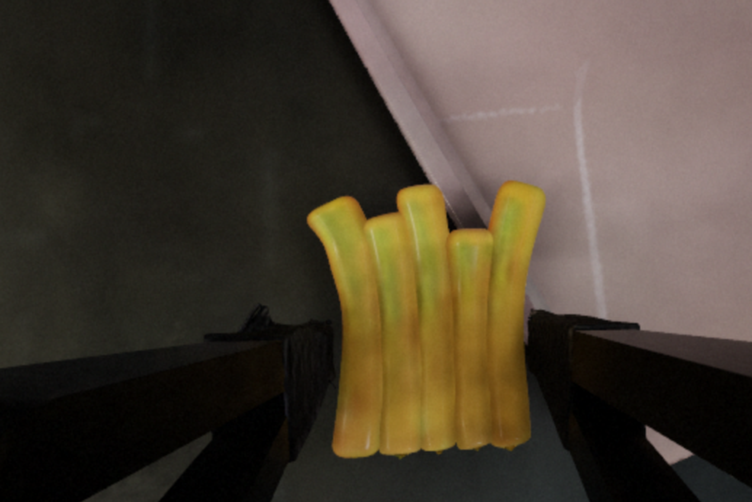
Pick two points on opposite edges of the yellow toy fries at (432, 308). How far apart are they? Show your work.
Actual size ≈ 5.6 cm
Endpoints: (424, 184), (442, 449)
Apparent size = √((442 − 424)² + (449 − 184)²) = 266 px
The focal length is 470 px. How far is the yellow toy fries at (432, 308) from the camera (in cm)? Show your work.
Depth = focal length × actual size / apparent size = 470 × 5.6 / 266 = 9.9 cm
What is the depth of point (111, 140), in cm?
14.6
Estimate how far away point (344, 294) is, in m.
0.105
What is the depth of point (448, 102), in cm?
14.7
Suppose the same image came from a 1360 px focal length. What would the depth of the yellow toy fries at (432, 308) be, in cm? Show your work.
Depth = focal length × actual size / apparent size = 1360 × 5.6 / 266 = 28.6 cm
